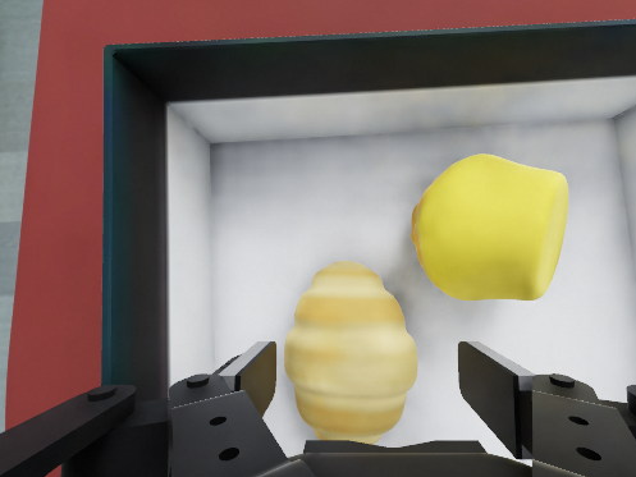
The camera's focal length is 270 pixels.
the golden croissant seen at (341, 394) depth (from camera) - 11 cm
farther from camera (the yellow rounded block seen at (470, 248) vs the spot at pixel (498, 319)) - the spot at pixel (498, 319)
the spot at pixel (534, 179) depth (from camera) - 9 cm
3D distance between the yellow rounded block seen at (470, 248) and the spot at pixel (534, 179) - 3 cm
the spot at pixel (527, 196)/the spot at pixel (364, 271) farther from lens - the spot at pixel (364, 271)
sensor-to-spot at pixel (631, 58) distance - 10 cm
